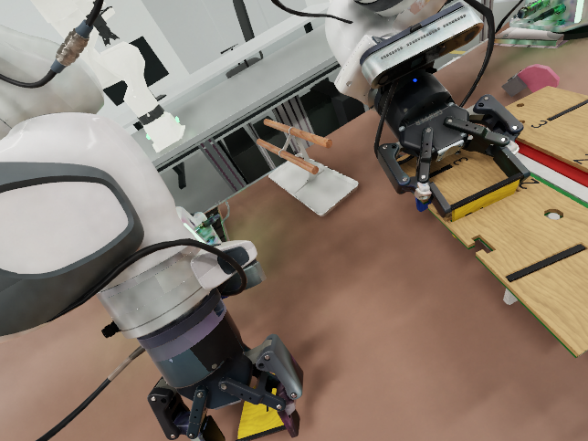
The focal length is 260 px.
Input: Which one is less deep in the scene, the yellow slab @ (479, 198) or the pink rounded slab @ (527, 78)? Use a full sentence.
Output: Of the yellow slab @ (479, 198) and the pink rounded slab @ (527, 78), the lower depth value goes to the yellow slab.
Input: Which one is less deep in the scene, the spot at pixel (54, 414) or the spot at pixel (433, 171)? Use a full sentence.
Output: Of the spot at pixel (54, 414) and the spot at pixel (433, 171), the lower depth value goes to the spot at pixel (433, 171).
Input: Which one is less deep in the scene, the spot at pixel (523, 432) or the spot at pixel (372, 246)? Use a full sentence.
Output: Of the spot at pixel (523, 432) and the spot at pixel (372, 246), the lower depth value goes to the spot at pixel (523, 432).
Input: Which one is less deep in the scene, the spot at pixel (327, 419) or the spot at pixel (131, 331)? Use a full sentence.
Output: Of the spot at pixel (327, 419) and the spot at pixel (131, 331), the lower depth value goes to the spot at pixel (131, 331).
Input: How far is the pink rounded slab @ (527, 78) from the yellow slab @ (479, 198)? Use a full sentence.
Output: The pink rounded slab @ (527, 78) and the yellow slab @ (479, 198) sit about 41.7 cm from each other.
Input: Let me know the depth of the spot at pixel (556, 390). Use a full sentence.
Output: The camera is separated from the spot at pixel (556, 390) by 23.6 cm.
